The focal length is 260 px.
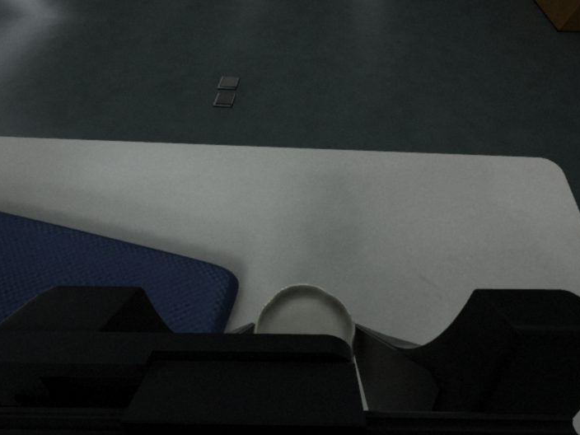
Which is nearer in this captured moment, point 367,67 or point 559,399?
point 559,399

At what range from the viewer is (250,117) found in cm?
145.9

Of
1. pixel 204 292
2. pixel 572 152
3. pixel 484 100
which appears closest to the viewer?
pixel 204 292

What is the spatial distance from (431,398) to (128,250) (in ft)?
1.06

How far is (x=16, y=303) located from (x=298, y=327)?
32.1cm

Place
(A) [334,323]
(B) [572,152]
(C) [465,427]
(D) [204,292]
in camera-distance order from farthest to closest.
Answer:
(B) [572,152]
(D) [204,292]
(A) [334,323]
(C) [465,427]

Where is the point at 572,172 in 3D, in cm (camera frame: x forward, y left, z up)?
(123.1, -142.6, 23.0)

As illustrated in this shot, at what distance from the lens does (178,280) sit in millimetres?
283

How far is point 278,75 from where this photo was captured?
1614 millimetres

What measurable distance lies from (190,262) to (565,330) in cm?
30.0

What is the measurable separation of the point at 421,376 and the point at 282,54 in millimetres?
2003

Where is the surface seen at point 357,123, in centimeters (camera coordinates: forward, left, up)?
(141.4, -38.5, 53.1)

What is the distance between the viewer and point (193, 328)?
262mm

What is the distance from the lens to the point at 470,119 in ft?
4.62

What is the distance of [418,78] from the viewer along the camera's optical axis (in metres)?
1.57

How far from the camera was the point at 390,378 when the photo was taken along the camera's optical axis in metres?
0.09

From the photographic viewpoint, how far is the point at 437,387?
0.06 m

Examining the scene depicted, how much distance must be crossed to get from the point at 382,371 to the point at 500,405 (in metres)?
0.06

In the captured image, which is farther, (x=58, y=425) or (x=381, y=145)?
(x=381, y=145)

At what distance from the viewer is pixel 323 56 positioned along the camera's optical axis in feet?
5.54

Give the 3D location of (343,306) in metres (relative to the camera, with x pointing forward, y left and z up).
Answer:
(0.134, -0.028, -0.046)

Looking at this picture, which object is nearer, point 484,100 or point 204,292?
point 204,292

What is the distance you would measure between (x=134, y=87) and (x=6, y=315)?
1.74 metres
